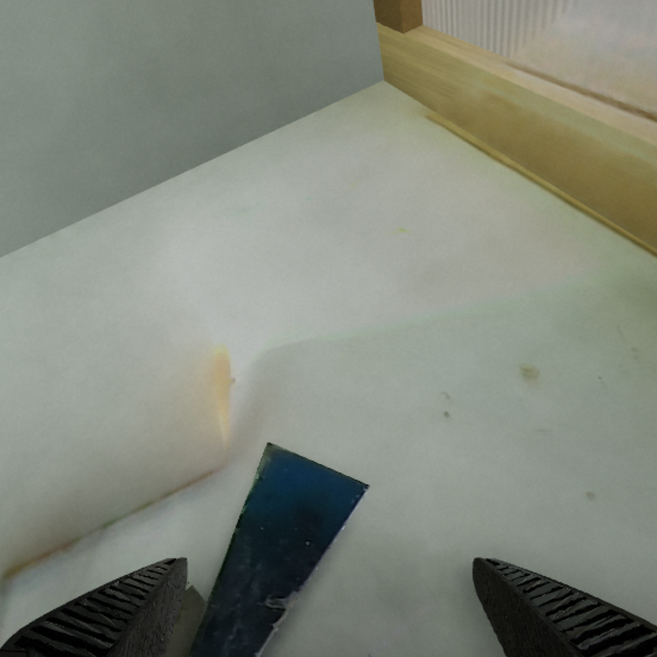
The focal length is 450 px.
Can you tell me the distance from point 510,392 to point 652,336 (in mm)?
71

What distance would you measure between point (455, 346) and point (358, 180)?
178mm

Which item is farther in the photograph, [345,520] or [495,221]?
[495,221]

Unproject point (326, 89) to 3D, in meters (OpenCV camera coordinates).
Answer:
(-0.003, -0.236, 0.441)

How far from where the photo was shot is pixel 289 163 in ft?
1.311

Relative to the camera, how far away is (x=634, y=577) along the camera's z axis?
0.544ft

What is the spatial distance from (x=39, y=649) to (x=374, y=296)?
0.723 ft

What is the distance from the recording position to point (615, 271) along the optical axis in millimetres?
248

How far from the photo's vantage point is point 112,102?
0.376 metres

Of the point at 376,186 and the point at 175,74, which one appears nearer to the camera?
the point at 376,186

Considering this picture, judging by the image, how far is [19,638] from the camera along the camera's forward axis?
0.098 meters

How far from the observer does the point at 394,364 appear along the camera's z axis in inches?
9.56

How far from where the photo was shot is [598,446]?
19.5cm

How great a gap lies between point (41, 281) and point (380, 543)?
1.168 ft

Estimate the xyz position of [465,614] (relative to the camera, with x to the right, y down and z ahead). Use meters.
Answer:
(0.050, 0.104, 0.169)

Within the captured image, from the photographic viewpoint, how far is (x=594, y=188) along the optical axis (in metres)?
0.271

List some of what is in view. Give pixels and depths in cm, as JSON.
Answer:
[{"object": "dark blue scraper", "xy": [244, 604], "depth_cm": 18.4}]

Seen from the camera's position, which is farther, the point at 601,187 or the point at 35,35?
the point at 35,35
